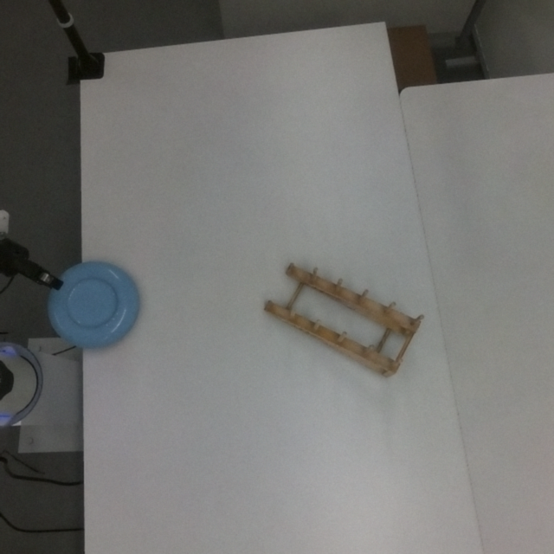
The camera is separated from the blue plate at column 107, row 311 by 1157 mm.
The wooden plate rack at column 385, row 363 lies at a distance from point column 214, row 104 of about 763 mm.
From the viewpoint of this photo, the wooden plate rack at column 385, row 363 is 1064 mm away.
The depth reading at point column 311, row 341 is 1171 mm.
